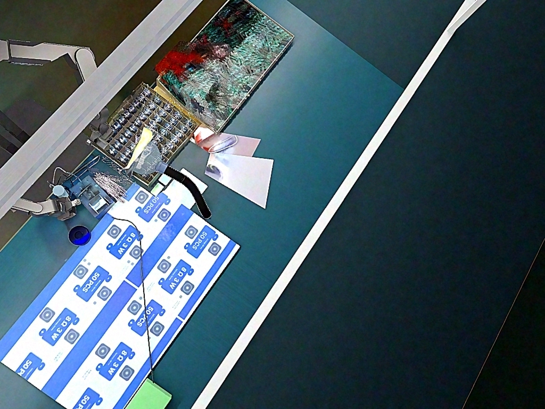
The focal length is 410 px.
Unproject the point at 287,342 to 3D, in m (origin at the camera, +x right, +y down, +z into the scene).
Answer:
(0.083, 0.756, 2.270)

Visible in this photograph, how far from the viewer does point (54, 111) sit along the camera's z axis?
300.4 centimetres

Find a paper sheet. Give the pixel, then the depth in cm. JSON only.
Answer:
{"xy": [253, 181], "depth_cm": 240.1}

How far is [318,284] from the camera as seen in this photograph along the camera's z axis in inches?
93.01

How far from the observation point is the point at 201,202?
2.25 metres

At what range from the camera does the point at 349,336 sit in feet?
7.67

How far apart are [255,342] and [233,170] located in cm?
96.8

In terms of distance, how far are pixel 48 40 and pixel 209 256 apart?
7.148 feet

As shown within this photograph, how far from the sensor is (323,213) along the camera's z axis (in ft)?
8.02

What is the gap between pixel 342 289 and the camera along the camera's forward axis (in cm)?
238.3

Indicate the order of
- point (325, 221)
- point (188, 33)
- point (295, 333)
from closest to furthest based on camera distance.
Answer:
point (295, 333), point (325, 221), point (188, 33)

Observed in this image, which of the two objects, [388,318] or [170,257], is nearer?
[170,257]

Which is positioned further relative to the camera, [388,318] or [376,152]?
[376,152]

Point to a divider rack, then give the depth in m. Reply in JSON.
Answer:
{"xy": [101, 144], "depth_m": 2.279}

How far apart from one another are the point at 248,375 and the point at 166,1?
180.1cm

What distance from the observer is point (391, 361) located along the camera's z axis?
235.8cm

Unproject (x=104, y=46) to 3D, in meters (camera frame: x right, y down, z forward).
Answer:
(-1.290, -1.209, 3.163)

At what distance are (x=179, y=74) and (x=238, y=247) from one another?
1.02m

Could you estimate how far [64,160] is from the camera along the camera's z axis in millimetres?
2712
